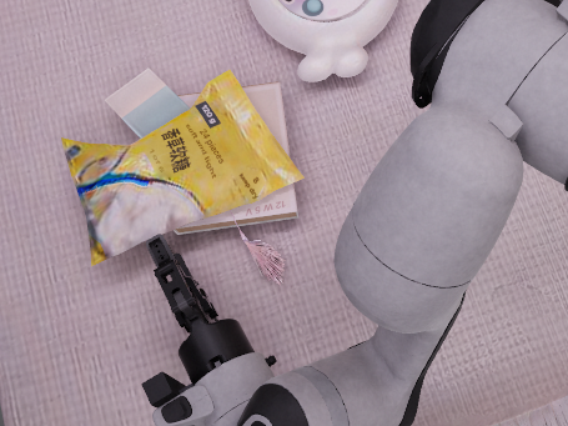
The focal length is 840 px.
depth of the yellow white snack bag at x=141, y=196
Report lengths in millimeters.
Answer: Depth: 993 millimetres.
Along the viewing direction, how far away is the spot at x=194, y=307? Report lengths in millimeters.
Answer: That's 913 millimetres.
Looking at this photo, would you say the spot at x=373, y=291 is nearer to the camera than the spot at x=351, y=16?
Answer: Yes
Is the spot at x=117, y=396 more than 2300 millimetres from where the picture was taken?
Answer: No
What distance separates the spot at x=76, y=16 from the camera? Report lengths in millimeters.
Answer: It's 1129 millimetres away.
